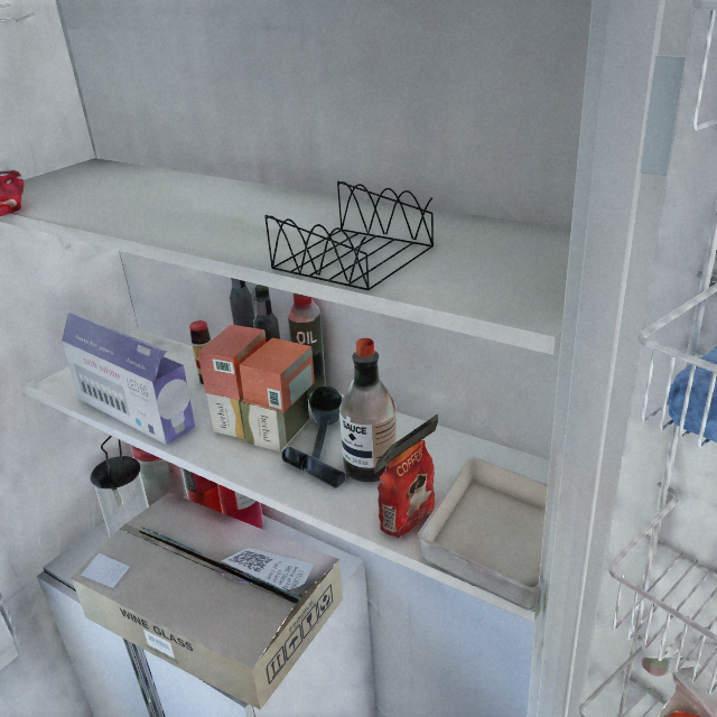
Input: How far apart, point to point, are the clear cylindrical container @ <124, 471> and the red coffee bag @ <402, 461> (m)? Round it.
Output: 0.8
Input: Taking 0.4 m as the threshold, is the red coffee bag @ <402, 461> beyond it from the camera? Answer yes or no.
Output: Yes.
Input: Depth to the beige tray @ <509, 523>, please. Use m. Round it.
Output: 1.0
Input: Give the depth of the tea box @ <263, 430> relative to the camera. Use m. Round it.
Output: 1.2
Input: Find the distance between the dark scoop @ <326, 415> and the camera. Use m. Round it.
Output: 1.3
